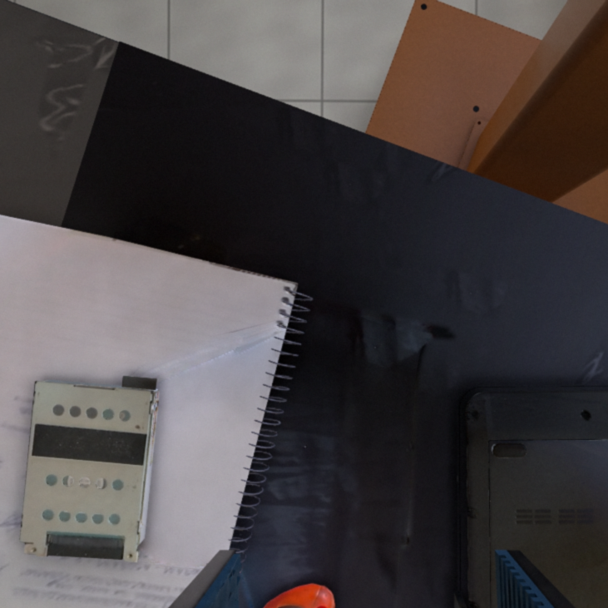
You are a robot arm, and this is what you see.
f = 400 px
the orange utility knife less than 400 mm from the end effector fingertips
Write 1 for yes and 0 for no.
1

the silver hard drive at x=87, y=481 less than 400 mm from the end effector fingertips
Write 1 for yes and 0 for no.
1

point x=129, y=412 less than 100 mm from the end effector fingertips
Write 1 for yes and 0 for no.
0

